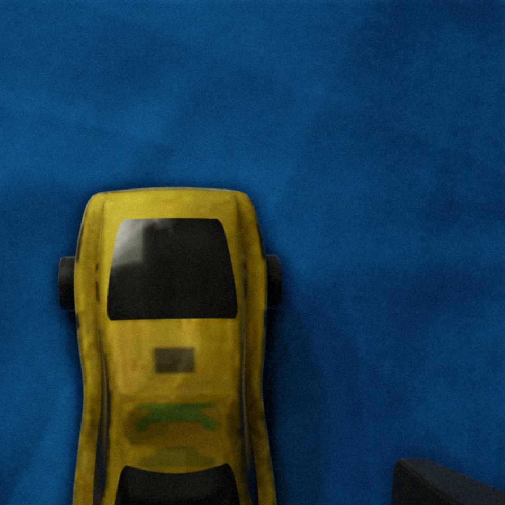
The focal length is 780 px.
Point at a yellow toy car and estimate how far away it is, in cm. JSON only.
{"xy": [190, 298], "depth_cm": 12.2}
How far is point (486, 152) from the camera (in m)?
0.150
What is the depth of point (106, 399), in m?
0.120
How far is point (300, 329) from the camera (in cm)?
14.1
